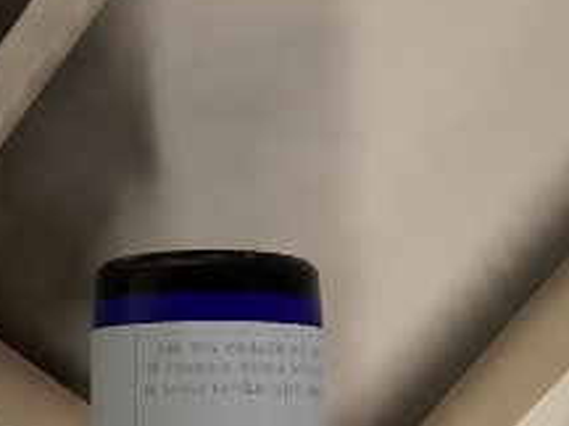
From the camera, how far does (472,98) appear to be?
18.4 centimetres

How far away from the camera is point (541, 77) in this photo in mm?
185

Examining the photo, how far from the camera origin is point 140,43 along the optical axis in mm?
178

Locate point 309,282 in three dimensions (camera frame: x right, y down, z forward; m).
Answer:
(0.002, 0.007, 0.116)

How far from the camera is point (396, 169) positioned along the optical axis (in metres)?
0.186

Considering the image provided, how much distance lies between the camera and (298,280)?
0.114 metres

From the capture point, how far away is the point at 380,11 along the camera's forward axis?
0.592 ft

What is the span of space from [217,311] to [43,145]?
0.081m

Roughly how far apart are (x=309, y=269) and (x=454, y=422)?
79 millimetres

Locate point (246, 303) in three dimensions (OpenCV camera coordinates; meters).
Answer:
(-0.004, 0.009, 0.109)

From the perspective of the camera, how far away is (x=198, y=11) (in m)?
0.178

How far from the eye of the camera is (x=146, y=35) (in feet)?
0.585

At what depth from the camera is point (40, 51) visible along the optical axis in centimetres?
15.3

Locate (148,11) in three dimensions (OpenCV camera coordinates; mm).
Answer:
(-21, -31, 178)
